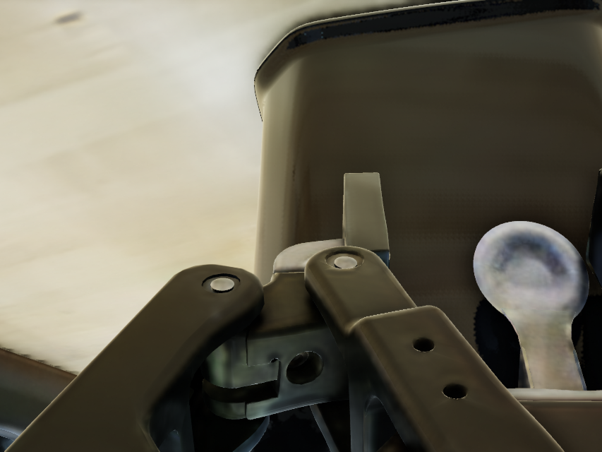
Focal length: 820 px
Query: How far is point (x=46, y=200) from where the picture was taken in millimetres? Don't use digits.
Result: three hundred twenty-three millimetres
Query: So how far is point (x=331, y=13) from point (x=46, y=200) in millimetres? Don't use digits.
Result: one hundred forty-four millimetres
Query: How far into the scene is point (x=531, y=101), counting from the camera in millimetres? Don't use digits.
Result: two hundred fifteen millimetres
Query: How far into the scene is point (x=331, y=13), counting from the camera in millimetres? Don't use digits.
Result: two hundred forty-six millimetres
Query: Looking at this photo, is point (x=35, y=438) farther from the camera than point (x=27, y=1)? (yes/no)
Result: no
Query: Which is the closer of the two, point (x=410, y=97) or point (x=221, y=305)?
Result: point (x=221, y=305)
Query: Could you work out the distance between point (x=35, y=438) and point (x=221, y=305) in millimetres? Don't use digits.
Result: thirty-two millimetres
